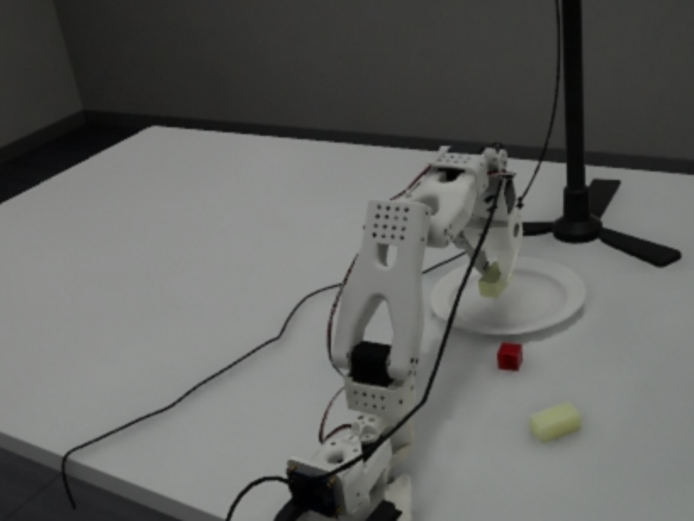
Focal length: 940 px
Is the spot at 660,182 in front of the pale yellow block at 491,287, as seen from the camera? No.
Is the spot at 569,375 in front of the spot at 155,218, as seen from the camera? Yes.
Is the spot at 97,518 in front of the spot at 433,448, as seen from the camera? No.
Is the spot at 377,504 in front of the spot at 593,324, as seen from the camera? Yes.
